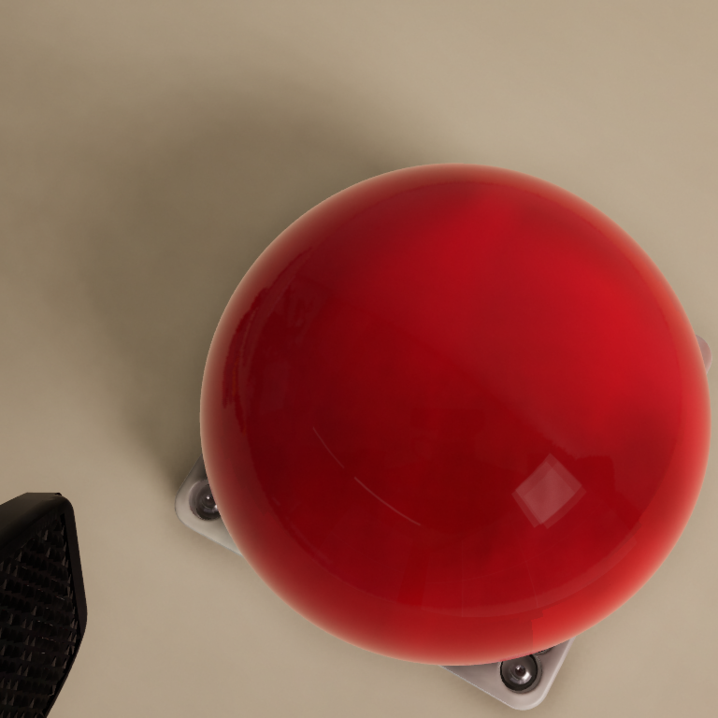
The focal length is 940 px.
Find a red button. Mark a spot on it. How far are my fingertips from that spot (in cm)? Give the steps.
Where the fingertips would meet: at (458, 565), depth ~ 12.7 cm
Red button: at (432, 494), depth ~ 13.6 cm
Ahead = object depth - fingertip depth = 13.6 - 12.7 = 0.9 cm
Right of the fingertips ~ -0.4 cm
Down from the fingertips ~ -0.8 cm
Distance = sqrt(ahead**2 + right**2 + down**2) = sqrt(0.9**2 + (-0.4)**2 + (-0.8)**2) = 1.3 cm
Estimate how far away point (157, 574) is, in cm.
20.3
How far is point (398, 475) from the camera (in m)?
0.136
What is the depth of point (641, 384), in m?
0.146
